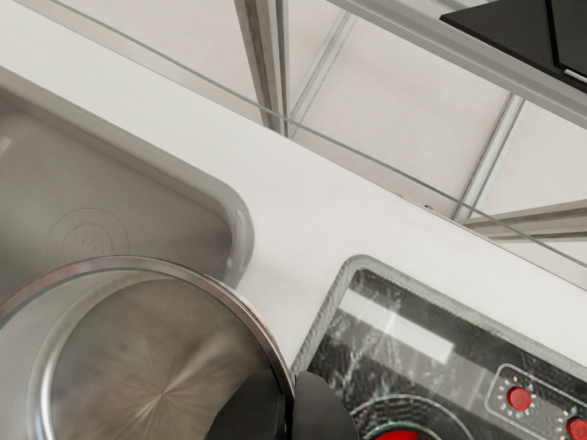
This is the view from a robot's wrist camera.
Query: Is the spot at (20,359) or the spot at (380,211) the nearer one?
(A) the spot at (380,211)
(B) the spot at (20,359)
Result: B
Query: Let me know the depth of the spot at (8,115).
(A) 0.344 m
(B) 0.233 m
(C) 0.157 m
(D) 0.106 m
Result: B
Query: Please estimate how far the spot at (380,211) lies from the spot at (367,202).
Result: 0.010 m
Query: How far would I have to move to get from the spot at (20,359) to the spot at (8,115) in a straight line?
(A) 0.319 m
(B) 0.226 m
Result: B
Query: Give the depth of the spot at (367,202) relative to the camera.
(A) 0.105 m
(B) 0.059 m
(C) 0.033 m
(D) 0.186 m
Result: D
